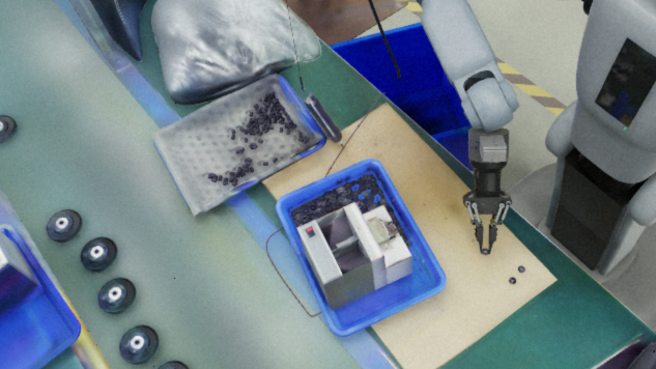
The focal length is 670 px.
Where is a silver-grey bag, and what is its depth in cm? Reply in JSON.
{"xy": [208, 54], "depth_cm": 159.0}
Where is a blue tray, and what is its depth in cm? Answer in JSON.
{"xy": [25, 338], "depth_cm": 131.9}
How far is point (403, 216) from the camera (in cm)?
138.7
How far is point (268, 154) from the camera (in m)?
1.51
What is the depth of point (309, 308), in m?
1.32
